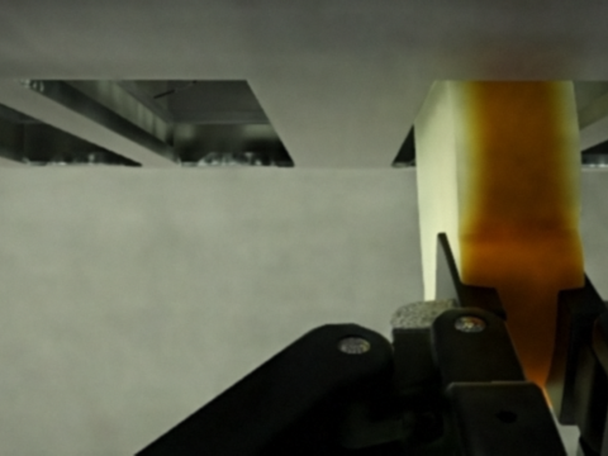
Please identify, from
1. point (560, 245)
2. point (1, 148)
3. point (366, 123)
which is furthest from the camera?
point (1, 148)

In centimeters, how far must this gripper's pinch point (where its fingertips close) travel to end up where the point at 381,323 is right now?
19.7

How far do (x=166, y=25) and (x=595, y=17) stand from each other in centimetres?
5.1

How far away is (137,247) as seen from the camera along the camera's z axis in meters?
0.379

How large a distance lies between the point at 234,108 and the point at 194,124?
0.017 m

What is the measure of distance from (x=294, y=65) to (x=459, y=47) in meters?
0.024

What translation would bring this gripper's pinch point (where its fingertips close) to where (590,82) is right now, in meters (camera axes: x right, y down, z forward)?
(0.024, -0.042, 0.011)

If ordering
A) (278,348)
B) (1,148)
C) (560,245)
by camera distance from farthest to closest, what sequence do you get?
(278,348) > (1,148) > (560,245)

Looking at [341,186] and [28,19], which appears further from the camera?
[341,186]

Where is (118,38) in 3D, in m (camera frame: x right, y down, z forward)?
(-0.023, -0.024, 0.106)

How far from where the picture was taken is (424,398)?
0.123 meters

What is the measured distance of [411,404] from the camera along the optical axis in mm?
123

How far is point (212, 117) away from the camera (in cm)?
25.5

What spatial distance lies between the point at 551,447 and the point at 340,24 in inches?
2.15

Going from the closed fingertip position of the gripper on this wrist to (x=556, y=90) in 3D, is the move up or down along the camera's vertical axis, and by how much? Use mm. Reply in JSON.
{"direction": "up", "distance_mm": 34}

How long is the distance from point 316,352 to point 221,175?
262mm

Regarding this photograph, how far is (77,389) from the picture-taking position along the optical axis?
37.9 centimetres

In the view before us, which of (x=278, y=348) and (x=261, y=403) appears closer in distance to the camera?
(x=261, y=403)

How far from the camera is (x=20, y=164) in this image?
0.855 feet

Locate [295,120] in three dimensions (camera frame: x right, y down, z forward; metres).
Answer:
(-0.002, -0.022, 0.169)

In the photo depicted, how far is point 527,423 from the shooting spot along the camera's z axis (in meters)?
0.097

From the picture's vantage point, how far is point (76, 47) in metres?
0.110

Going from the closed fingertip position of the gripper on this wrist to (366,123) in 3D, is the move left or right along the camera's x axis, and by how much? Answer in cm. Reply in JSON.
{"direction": "left", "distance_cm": 2.7}

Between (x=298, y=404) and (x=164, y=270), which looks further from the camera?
(x=164, y=270)

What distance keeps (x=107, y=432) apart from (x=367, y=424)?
28.0 centimetres

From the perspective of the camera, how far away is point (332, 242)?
0.371 m

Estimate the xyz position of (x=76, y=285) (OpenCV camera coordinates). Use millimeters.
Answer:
(-103, 26, 381)
